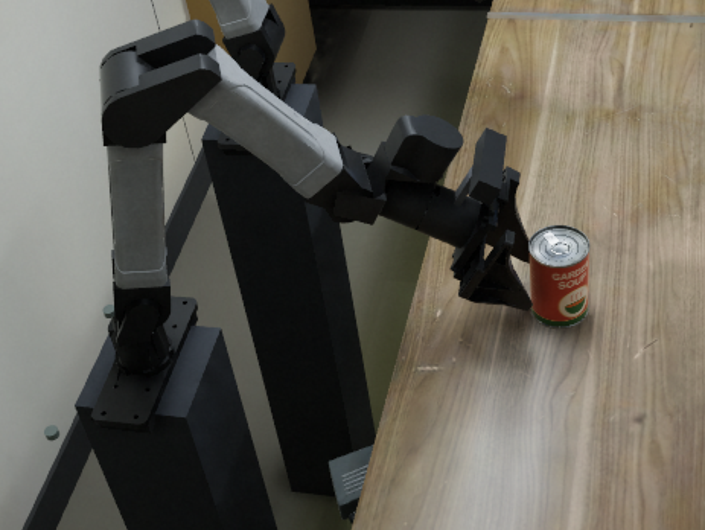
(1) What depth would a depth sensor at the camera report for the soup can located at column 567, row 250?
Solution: Roughly 1.36 metres.
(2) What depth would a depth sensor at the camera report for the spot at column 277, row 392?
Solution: Roughly 2.15 metres.
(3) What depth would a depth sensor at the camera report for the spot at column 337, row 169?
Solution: Roughly 1.26 metres.
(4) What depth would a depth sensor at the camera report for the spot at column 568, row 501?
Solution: Roughly 1.25 metres.
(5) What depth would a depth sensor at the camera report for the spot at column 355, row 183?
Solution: Roughly 1.28 metres.
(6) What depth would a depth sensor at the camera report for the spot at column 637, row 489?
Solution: Roughly 1.25 metres.
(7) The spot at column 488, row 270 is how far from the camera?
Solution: The spot at column 488, row 270 sits about 1.31 metres away.
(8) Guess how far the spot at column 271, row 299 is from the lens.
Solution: It's about 1.98 metres away.
